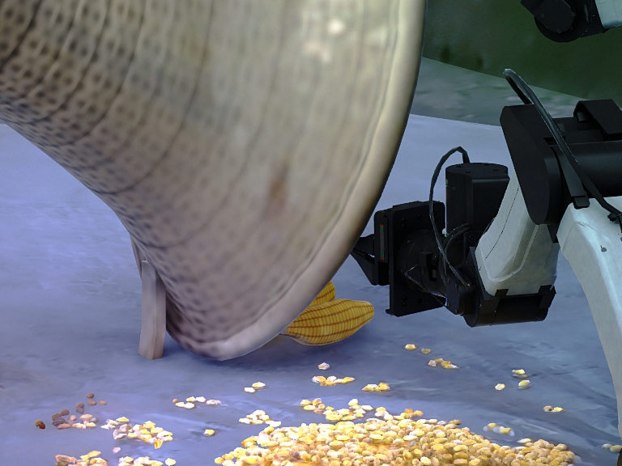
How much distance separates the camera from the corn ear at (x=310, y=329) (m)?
2.50

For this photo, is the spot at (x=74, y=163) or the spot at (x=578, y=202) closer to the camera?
spot at (x=578, y=202)

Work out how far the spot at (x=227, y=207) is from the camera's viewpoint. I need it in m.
2.34

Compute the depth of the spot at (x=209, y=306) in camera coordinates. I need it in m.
2.43

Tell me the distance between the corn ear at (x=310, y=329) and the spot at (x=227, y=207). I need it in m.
0.21

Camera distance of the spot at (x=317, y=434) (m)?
2.15

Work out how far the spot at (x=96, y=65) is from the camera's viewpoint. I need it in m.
2.21

